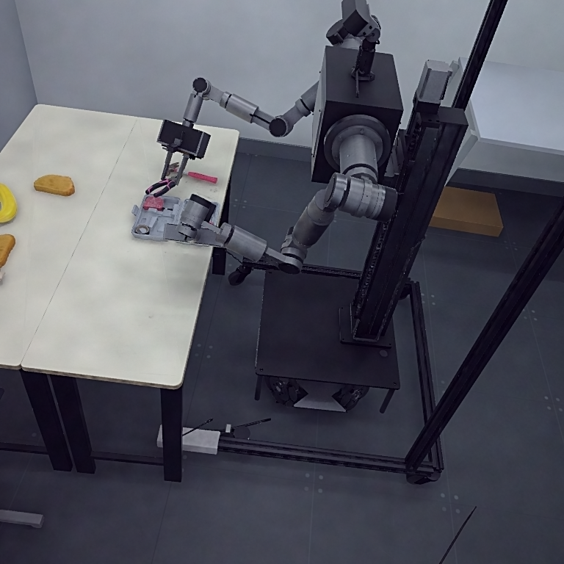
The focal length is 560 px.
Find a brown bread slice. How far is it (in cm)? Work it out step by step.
Pixel: (44, 182)
Edge pixels: (34, 182), (74, 187)
Span in pixels = √((74 - 34)² + (187 - 182)²) = 40 px
True span ≈ 12.9 cm
Distance from the camera = focal length · true span / span in pixels = 560 · 12.9 / 40 = 180.6 cm
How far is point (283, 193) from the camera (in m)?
3.119
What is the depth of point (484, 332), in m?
1.415
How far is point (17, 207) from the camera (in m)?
1.742
